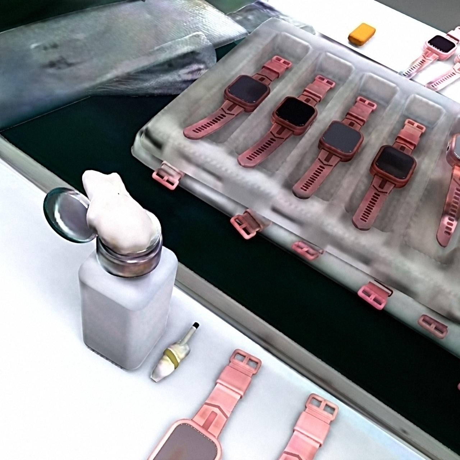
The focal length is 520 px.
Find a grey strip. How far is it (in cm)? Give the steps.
Location: (210, 293)
Edges: (306, 378), (319, 359)
Size in pixels = sqrt((319 - 306)**2 + (378 - 359)**2) = 23 px
True size ~ 2.0 cm
Depth = focal length * true size / size in pixels = 520 * 2.0 / 23 = 45.2 cm
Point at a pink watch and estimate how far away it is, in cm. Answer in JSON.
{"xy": [201, 432], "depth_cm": 38.5}
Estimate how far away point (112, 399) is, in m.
0.40
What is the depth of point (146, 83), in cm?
63.0
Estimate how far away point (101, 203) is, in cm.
29.6
